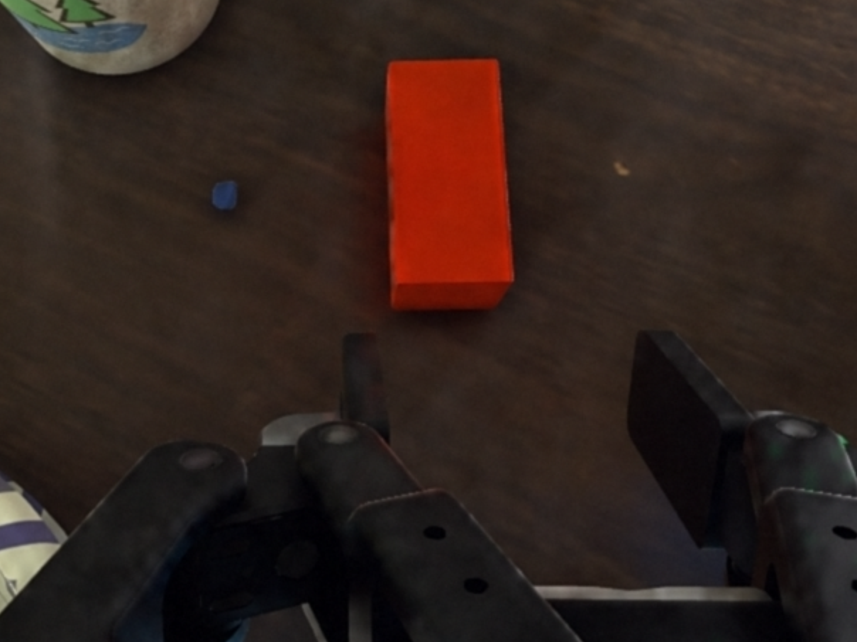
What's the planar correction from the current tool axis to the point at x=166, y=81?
Move 8.0 centimeters left and 4.0 centimeters up.
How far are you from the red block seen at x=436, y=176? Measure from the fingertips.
The gap is 6.7 centimeters.
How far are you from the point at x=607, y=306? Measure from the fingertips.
The gap is 8.4 centimeters.
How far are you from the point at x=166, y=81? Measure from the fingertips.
The gap is 14.3 centimeters.
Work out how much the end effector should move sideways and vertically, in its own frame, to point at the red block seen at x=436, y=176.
Move 0.6 centimeters left and 2.3 centimeters up.
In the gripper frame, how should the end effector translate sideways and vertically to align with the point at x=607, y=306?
It's 4.2 centimeters right and 1.5 centimeters down.
